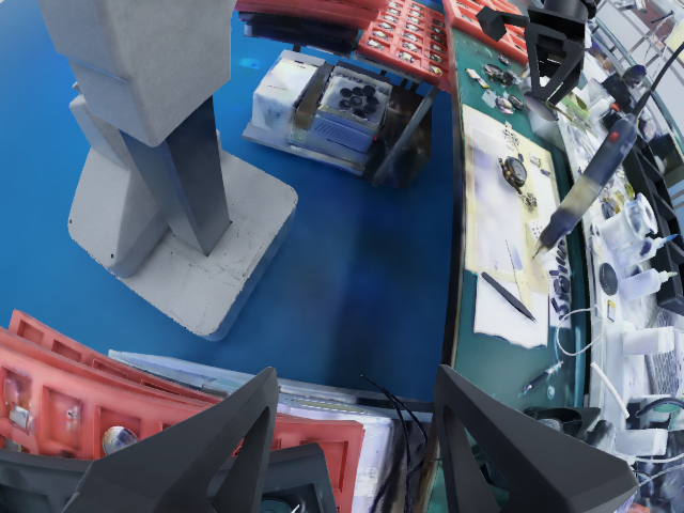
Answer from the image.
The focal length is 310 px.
Q: Does reaching the work mat at (x=485, y=198) mean moving the hand left or right?
A: Right
Q: How far away from the fingertips is the electric screwdriver at (x=615, y=138)? A rough figure will do.
A: 0.42 meters
Q: which direction should the robot hand go, and how much, to face the tray at (x=100, y=375) straight on
A rough figure will do.
A: 0.27 meters to the left; 0.13 meters down
Q: Which way must you shift to be aligned with the point at (x=95, y=357): left or right?
A: Left
Q: whats the distance gripper tips -> the point at (x=653, y=348)
A rough figure will do.
A: 0.38 meters
